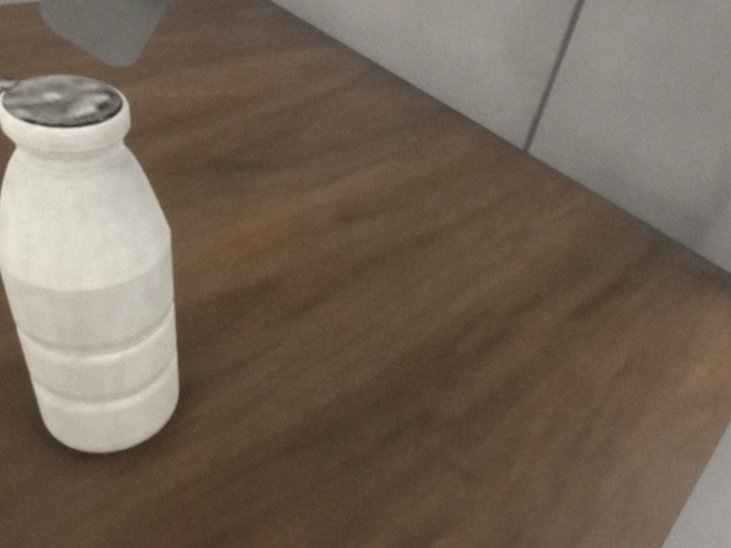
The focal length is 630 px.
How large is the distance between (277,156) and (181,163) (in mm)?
61

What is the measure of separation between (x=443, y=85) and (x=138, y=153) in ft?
0.84

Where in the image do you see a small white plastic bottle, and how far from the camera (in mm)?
(49,257), 189 mm

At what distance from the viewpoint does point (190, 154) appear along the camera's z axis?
1.371ft

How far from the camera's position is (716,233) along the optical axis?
0.41 metres

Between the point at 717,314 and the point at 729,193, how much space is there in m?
0.09

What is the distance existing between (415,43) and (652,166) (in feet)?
0.75

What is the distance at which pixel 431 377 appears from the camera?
30.8 centimetres

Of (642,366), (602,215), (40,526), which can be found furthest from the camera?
(602,215)

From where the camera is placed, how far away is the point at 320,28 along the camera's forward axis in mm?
614

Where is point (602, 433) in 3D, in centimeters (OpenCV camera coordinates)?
(11.6, 7.8, 29.6)

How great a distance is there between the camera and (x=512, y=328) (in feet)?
1.12

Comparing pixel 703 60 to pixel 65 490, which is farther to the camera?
pixel 703 60

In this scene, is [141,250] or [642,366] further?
[642,366]

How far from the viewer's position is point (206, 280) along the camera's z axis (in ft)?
1.10

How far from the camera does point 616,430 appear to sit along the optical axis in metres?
0.30

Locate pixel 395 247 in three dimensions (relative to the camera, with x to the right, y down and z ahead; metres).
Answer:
(0.020, -0.016, 0.379)

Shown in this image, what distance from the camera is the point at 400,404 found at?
0.961 ft
